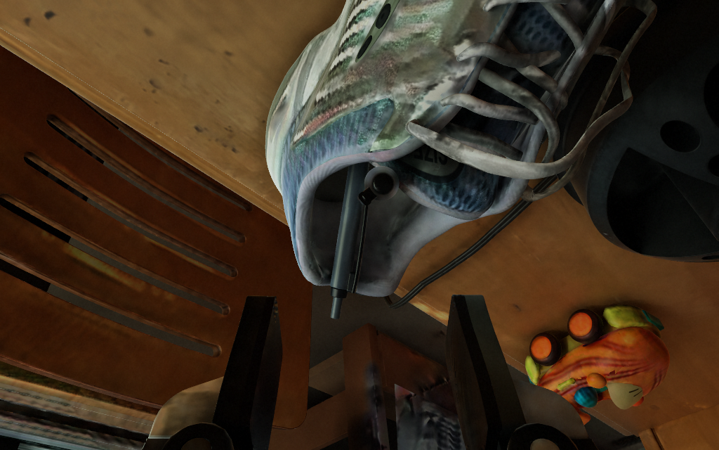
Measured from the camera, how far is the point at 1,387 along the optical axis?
459 millimetres

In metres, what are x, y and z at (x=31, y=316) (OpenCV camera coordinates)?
(-0.223, 0.062, 0.350)

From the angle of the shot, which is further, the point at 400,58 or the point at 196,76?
the point at 196,76

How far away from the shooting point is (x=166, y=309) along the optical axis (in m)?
0.435

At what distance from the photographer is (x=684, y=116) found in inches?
8.97

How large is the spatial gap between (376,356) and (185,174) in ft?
2.735

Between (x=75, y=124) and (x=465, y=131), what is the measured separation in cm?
35.9

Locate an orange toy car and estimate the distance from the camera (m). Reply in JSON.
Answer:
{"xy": [605, 356], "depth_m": 0.421}

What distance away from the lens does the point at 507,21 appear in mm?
168

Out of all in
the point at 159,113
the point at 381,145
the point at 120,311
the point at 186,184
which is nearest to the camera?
the point at 381,145

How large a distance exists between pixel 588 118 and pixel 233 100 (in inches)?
7.39

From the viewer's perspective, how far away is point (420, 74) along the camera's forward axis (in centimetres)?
17.6

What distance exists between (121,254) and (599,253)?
1.239 ft

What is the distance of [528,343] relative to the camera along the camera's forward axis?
48.2cm

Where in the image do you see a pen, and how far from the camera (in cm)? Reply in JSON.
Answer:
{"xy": [350, 228], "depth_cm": 22.4}

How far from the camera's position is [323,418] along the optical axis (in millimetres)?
1660

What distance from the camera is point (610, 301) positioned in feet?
1.453

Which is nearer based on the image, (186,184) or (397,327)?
(186,184)

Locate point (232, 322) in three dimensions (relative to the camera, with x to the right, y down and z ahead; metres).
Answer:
(-0.119, 0.091, 0.481)
